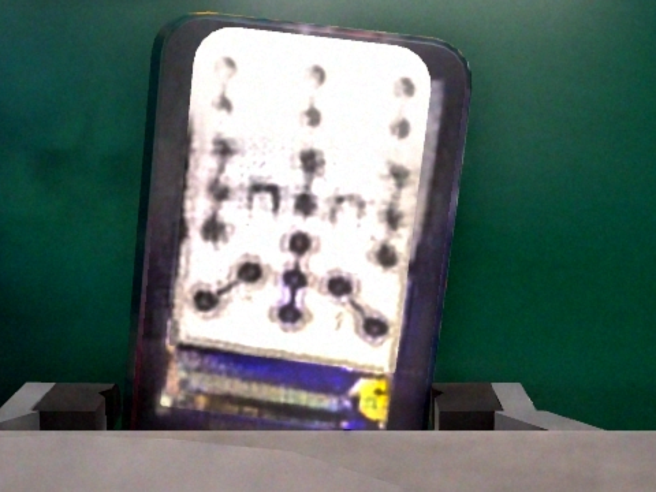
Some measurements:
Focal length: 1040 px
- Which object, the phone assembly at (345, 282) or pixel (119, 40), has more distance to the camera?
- pixel (119, 40)
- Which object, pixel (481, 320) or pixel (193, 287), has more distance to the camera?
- pixel (481, 320)
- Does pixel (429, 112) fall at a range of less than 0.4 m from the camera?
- yes
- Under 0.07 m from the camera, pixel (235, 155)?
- no
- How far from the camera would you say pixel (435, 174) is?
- approximately 0.159 m
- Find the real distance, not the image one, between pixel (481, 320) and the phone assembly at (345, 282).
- approximately 0.054 m
